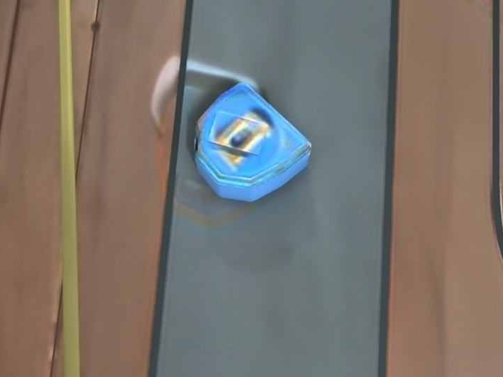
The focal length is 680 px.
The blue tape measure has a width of 2.5 in.
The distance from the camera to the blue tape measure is 15.4 in.
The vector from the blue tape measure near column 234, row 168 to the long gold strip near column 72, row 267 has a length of 4.6 in.
